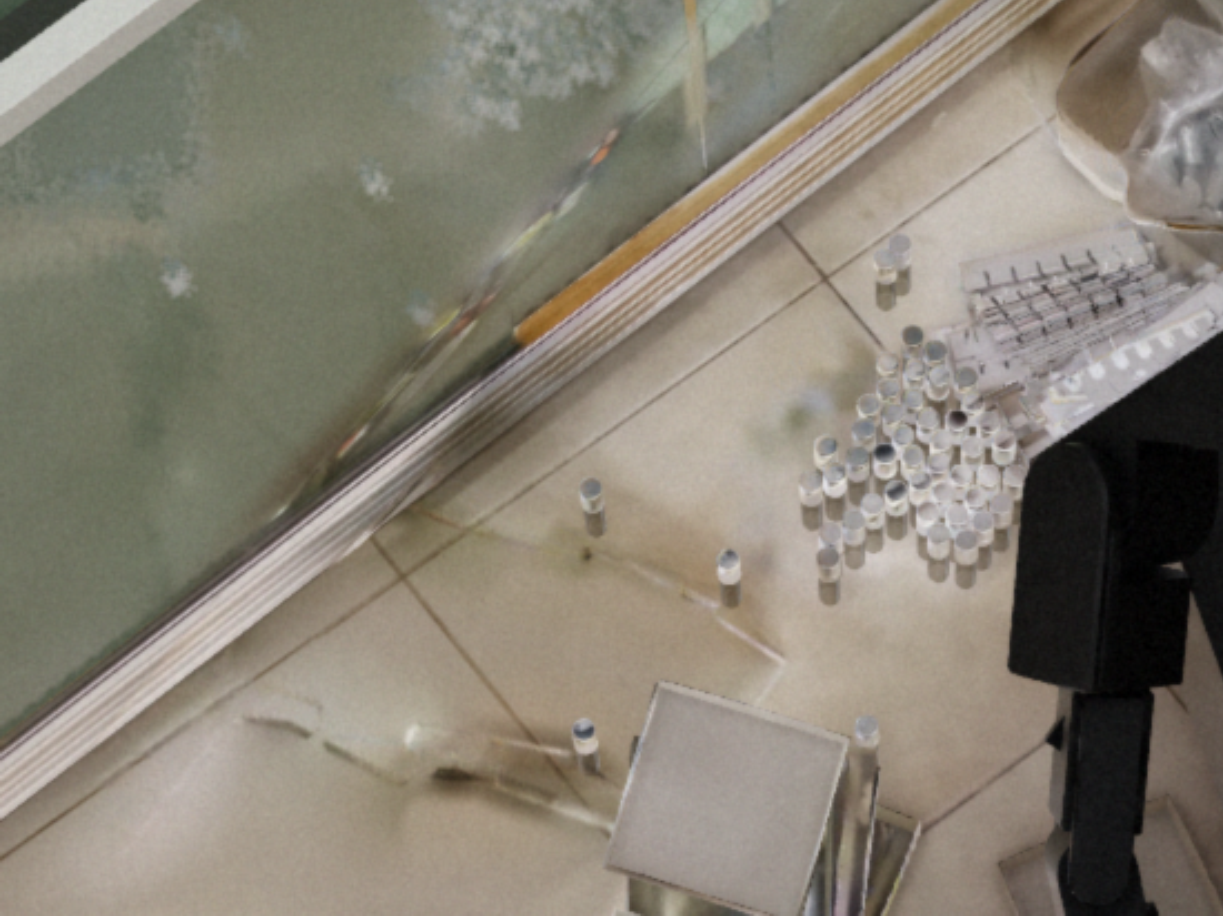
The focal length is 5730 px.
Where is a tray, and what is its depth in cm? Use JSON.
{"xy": [719, 797], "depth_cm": 414.7}
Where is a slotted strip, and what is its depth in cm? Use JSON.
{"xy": [1172, 330], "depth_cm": 433.9}
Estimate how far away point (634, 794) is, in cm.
413.8
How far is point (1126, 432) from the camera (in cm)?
387.4
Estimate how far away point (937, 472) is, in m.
4.275
